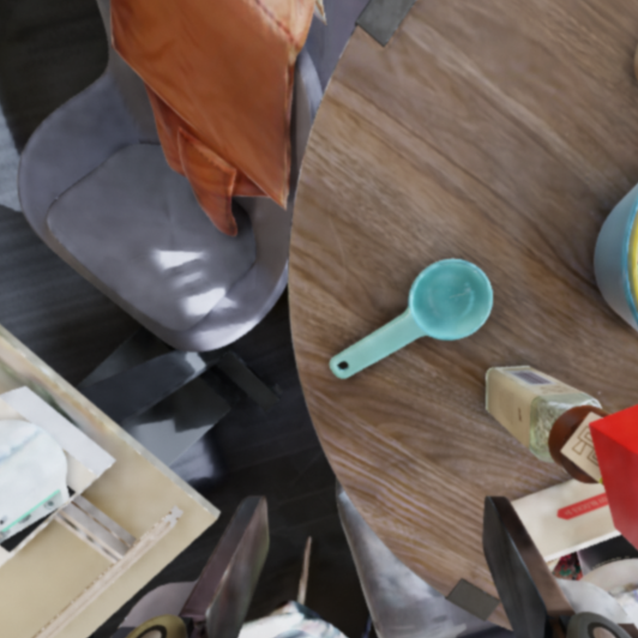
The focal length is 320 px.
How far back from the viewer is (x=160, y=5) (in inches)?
21.08

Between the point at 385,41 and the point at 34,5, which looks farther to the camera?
the point at 34,5

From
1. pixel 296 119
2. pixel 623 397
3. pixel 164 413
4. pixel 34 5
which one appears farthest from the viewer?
pixel 34 5

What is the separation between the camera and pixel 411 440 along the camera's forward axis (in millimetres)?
281

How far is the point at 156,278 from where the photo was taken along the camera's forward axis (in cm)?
95.6

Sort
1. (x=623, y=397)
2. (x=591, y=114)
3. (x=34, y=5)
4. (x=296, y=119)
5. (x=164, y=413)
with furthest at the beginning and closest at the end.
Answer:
1. (x=34, y=5)
2. (x=164, y=413)
3. (x=296, y=119)
4. (x=623, y=397)
5. (x=591, y=114)

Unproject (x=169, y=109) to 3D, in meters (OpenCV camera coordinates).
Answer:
(-0.275, -0.408, 0.700)

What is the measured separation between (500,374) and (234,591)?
237mm

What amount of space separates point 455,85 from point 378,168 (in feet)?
0.290

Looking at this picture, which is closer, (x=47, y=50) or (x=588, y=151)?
(x=588, y=151)

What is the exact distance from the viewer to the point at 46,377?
2.054 feet

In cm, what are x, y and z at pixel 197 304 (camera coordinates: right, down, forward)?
(-30.9, -3.8, 94.9)

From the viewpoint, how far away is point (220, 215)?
83.6 cm

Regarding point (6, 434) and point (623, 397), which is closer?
point (623, 397)

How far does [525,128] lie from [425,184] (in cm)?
9.4

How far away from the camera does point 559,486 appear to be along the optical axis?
0.268 metres

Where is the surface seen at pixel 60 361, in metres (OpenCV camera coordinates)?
(-0.953, 0.168, 1.432)

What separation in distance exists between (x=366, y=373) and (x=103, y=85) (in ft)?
3.302

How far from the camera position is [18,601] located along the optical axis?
2.245 feet

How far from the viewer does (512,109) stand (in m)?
0.239

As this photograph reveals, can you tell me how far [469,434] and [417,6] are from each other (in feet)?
1.159

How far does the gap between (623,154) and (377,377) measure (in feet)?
0.928

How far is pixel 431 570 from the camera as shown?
0.968ft
